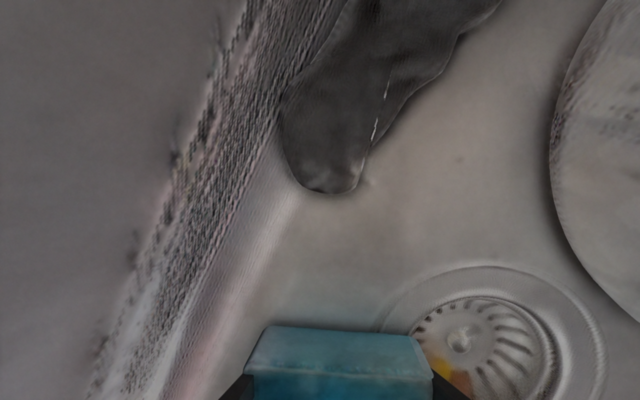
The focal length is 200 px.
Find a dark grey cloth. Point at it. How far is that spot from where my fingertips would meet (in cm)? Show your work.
Where the fingertips would meet: at (336, 365), depth ≈ 10.0 cm
Dark grey cloth: at (365, 37), depth ≈ 7.8 cm
Ahead = object depth - fingertip depth = 7.8 - 10.0 = -2.2 cm
Right of the fingertips ≈ 1.0 cm
Down from the fingertips ≈ -14.9 cm
Straight-line distance = √(ahead² + right² + down²) = √((-2.2)² + 1.0² + (-14.9)²) = 15.1 cm
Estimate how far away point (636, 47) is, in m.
0.059
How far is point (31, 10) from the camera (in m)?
0.032
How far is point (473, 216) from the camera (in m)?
0.095
